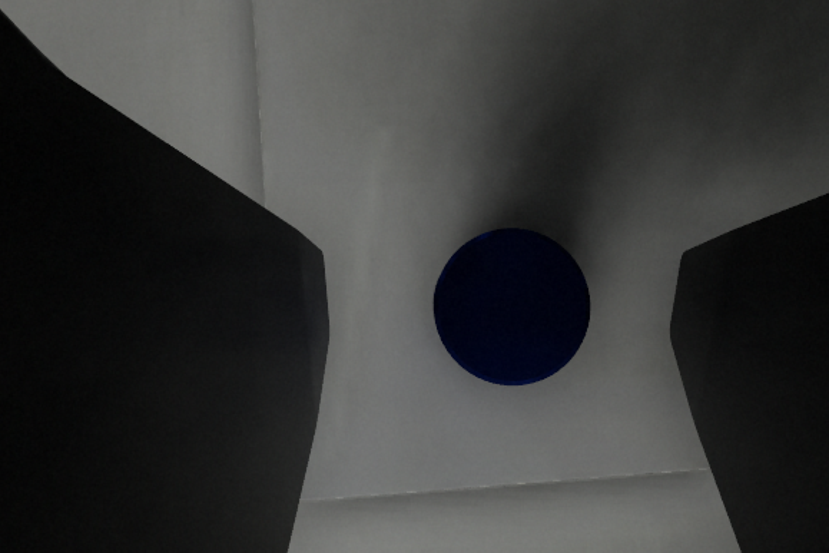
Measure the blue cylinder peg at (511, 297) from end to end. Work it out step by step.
Actual size ≈ 1.6 cm
Edges: (511, 228), (511, 385)
Size in the image = 385 − 228 = 157 px
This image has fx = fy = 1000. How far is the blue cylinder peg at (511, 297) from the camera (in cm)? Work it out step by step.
Distance from the camera = focal length × actual size ÷ size in the image = 1000 × 1.6 ÷ 157 = 10.2 cm
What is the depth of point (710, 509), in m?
0.15
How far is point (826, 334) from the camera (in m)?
0.07
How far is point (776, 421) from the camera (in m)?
0.08
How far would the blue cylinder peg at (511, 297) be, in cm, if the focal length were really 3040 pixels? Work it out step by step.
Distance from the camera = focal length × actual size ÷ size in the image = 3040 × 1.6 ÷ 157 = 31.0 cm
